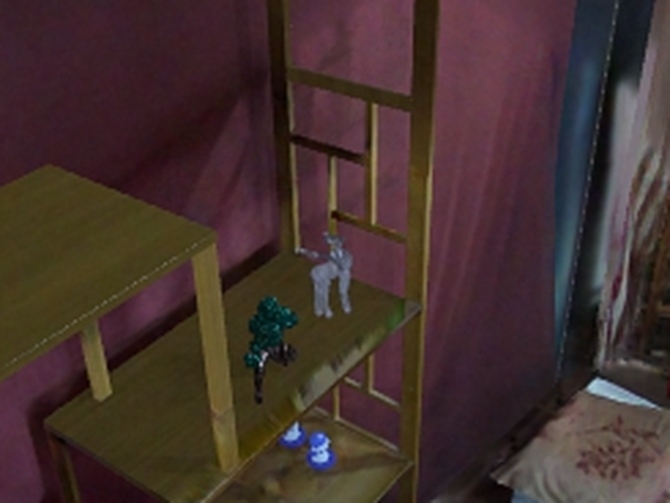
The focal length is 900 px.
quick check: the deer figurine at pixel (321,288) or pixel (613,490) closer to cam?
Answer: The deer figurine at pixel (321,288).
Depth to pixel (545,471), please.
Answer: 1.97 meters.
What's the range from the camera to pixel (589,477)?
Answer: 1.93 meters.
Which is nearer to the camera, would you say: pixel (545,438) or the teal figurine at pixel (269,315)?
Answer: The teal figurine at pixel (269,315).
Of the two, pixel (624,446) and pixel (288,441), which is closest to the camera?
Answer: Pixel (288,441).
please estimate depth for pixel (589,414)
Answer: 2.09 meters.
